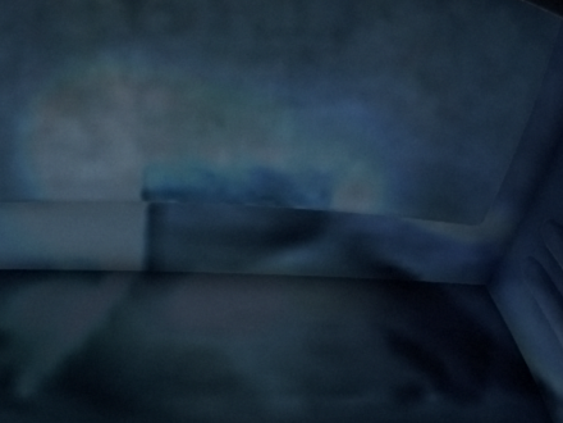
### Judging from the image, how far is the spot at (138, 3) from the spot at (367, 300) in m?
0.130

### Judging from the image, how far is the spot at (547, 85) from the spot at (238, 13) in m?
0.111

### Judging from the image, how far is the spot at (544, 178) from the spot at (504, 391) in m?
0.082

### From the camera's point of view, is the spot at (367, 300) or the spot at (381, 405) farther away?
spot at (367, 300)

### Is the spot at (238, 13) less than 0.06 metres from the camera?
no

